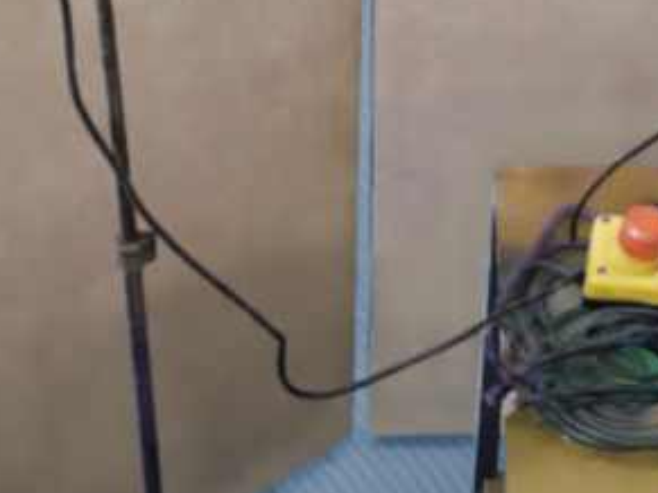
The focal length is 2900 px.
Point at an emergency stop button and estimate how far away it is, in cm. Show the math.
Position in the image: (616, 277)
Opposite edges: (628, 307), (639, 206)
Apparent span = sqrt((639 - 628)**2 + (307 - 206)**2) = 102 px
Real span ~ 8.8 cm
Distance from the camera = focal length * real span / apparent span = 2900 * 8.8 / 102 = 250.2 cm
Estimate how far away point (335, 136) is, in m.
2.694
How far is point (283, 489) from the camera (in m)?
3.033
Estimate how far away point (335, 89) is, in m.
2.647
